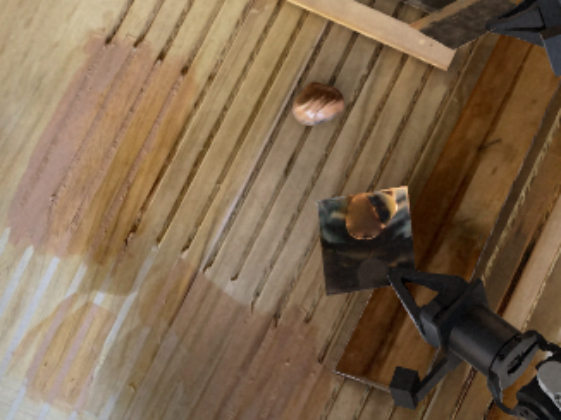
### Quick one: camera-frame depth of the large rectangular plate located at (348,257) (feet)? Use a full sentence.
As far as I can tell, the large rectangular plate located at (348,257) is 8.7 feet from the camera.

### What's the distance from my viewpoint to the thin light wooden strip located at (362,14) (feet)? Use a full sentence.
The range from the camera to the thin light wooden strip located at (362,14) is 9.3 feet.

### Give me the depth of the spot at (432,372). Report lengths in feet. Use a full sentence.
The distance from the camera to the spot at (432,372) is 8.4 feet.

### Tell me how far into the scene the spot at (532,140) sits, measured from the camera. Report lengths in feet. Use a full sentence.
The spot at (532,140) has a depth from the camera of 9.1 feet.

